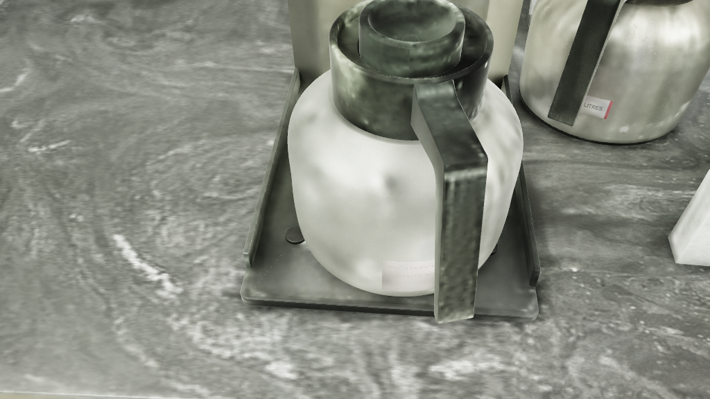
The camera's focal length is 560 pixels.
> Can you tell how far pixel 583,57 is from the camera? Measure in inches. Digits only.
17.5
> need distance the silver coffee pot near 378,228 to pixel 539,364
Measure in inches. Digits only.
5.8
> Estimate how far from the lens pixel 356,196 is. Measure in inches. Digits only.
13.4
> Estimate the distance between the camera and the silver coffee pot near 378,228. Measure in inches. Digits only.
13.7
> In terms of depth, which comes first from the camera: pixel 706,5 or pixel 539,364?
pixel 539,364
> Need depth of pixel 110,97 from the camera. Measure in inches. Digits only.
23.8
> Checking: how far is pixel 34,327 from my camera right now? Measure in inches. Digits only.
16.0
